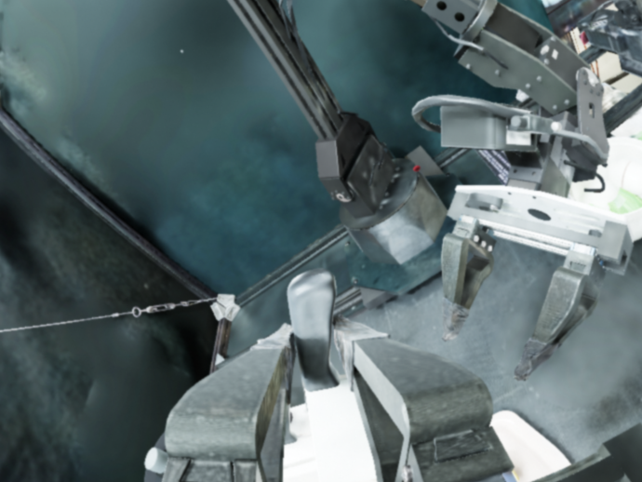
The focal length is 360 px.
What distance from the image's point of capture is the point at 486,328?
0.350 meters

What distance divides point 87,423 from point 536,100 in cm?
63.7

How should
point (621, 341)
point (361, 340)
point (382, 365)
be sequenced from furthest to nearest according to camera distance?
point (621, 341) > point (361, 340) > point (382, 365)

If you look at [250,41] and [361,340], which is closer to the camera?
[361,340]

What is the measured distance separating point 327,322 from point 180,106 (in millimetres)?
531

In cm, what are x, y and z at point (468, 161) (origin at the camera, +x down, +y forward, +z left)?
(-13.0, 54.8, -24.3)

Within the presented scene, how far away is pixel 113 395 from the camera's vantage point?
0.440 metres

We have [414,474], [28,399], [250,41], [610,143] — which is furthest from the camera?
[250,41]

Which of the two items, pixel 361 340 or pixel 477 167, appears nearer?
pixel 361 340

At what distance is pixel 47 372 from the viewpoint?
1.216ft

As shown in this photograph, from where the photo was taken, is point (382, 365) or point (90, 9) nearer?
point (382, 365)

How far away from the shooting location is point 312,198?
682 mm

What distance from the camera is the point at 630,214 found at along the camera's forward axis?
0.791ft

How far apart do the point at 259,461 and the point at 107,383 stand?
516 mm

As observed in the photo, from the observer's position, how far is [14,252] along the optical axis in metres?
0.412

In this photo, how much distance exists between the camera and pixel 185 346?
62.2 centimetres

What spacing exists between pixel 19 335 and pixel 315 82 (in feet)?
1.660

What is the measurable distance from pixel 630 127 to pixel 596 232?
1.812ft

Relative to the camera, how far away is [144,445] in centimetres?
43.1

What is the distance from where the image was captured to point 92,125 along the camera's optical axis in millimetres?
506

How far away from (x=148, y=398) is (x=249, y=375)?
0.521 meters

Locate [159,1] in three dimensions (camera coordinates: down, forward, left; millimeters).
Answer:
(-366, 426, 245)

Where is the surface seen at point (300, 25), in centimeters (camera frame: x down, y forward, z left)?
(-35.2, 51.5, 3.1)
